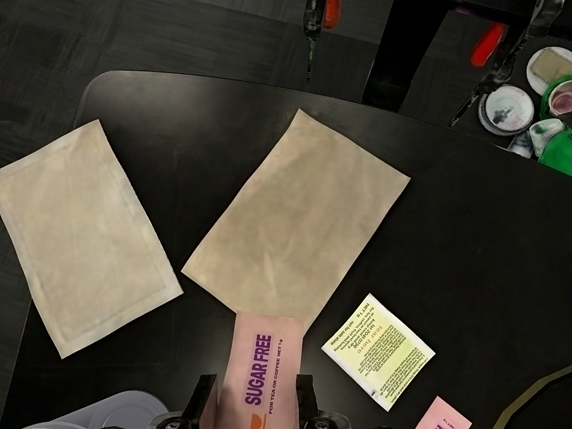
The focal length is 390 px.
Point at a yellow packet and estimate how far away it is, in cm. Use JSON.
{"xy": [380, 353], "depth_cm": 29.2}
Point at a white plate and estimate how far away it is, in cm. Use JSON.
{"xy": [513, 116], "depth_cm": 131.9}
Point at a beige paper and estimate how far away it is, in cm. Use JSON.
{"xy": [324, 181], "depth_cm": 31.5}
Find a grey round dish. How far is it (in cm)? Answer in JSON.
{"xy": [485, 124], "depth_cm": 131.4}
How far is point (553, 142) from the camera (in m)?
1.169
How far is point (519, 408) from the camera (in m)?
0.020
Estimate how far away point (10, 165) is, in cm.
32.7
